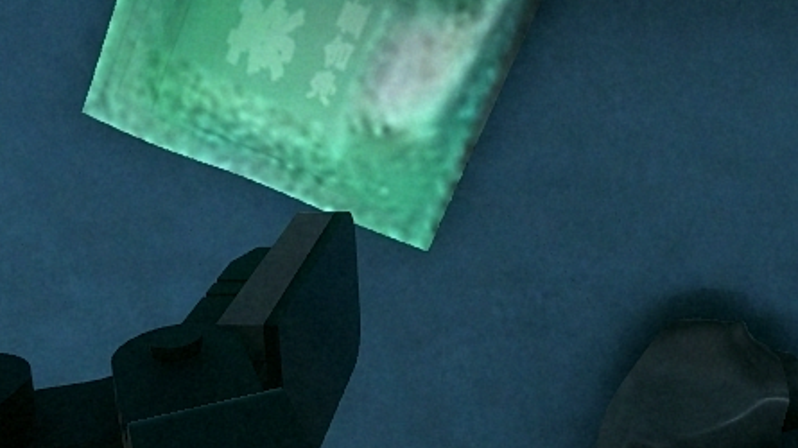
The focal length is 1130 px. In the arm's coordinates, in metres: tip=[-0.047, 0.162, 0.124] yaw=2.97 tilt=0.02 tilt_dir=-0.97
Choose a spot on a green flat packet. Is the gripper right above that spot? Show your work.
Green flat packet: pixel (381, 52)
Going straight down, the gripper lands at: (590, 95)
Error right in the image ≈ -0.046 m
Error up in the image ≈ 0.012 m
Image right, in the arm's axes = (cos(yaw), sin(yaw)) = (cos(2.97), sin(2.97)) = (-0.985, 0.171)
Image up, in the arm's axes = (-sin(yaw), cos(yaw)) = (-0.171, -0.985)
Move = error right * image right + error up * image up = -0.046 * (-0.985, 0.171) + 0.012 * (-0.171, -0.985) = (0.043, -0.020) m
Goal = tip + move = (-0.047, 0.162) + (0.043, -0.020) = (-0.004, 0.142) m
Distance to move = sqrt(0.043^2 + (-0.020)^2) = 0.047 m
Lined up (within 0.02 m)? 0.047 >= 0.02, so no
